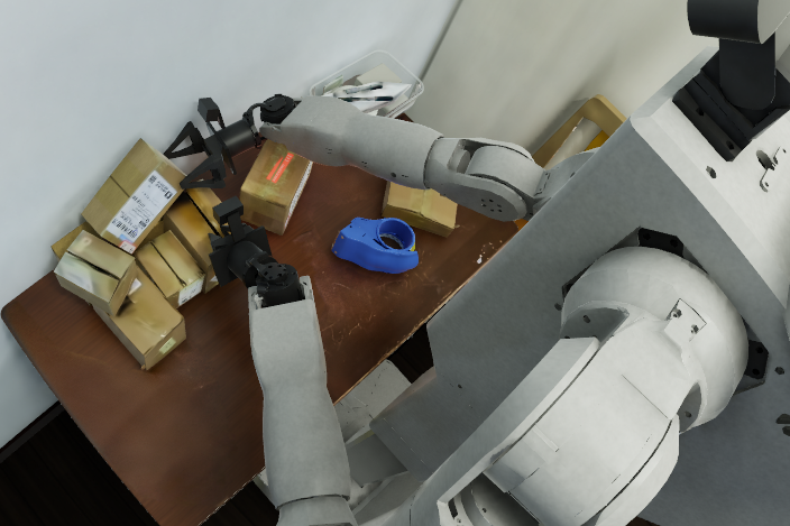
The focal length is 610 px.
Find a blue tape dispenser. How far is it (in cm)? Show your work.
Pixel: (359, 245)
Endpoints: (332, 245), (415, 245)
Apparent size = 415 - 332 = 83 px
True size ≈ 16.4 cm
Distance = focal length × true size / apparent size = 610 × 16.4 / 83 = 120.5 cm
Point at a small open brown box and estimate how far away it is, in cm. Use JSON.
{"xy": [89, 275], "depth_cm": 92.3}
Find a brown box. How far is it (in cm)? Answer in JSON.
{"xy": [148, 310], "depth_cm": 99.4}
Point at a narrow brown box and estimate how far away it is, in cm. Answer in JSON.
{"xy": [184, 280], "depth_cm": 102.4}
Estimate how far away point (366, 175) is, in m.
1.32
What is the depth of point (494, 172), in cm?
86.8
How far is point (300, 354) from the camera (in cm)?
78.0
